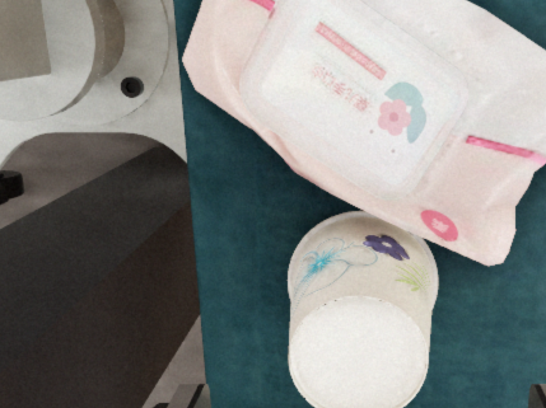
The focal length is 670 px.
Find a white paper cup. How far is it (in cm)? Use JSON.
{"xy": [334, 268], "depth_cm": 26.7}
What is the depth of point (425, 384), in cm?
34.4
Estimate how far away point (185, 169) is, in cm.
87.4
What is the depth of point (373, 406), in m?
0.26
